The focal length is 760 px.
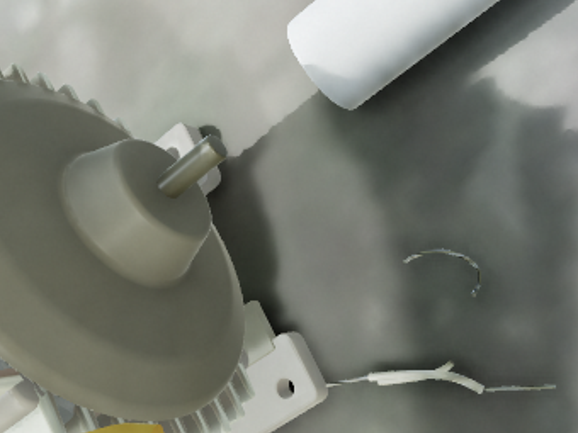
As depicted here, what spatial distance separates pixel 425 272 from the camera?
31.3 cm

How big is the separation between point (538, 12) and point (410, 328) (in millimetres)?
136

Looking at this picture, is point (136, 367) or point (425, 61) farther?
point (425, 61)

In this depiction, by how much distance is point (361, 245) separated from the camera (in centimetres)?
33.0

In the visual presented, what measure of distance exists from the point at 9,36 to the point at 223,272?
9.43 inches

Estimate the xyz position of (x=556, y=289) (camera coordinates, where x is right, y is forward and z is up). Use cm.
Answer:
(10.3, 28.2, -2.8)

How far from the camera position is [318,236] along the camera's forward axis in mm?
342

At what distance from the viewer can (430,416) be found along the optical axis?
307 millimetres

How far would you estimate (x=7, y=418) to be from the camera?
217 mm

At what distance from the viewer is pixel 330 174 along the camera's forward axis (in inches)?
13.42

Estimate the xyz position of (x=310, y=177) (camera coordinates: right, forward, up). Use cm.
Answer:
(1.0, 34.6, 1.7)

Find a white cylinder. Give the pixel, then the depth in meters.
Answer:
[376, 46], 0.291 meters

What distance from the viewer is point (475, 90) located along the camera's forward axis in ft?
1.006

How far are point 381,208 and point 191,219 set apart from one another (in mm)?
98

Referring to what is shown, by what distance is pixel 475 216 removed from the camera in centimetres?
30.3

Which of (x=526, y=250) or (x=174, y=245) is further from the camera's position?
(x=526, y=250)

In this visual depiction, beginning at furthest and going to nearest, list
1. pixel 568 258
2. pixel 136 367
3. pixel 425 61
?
1. pixel 425 61
2. pixel 568 258
3. pixel 136 367

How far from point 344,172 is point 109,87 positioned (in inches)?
5.83
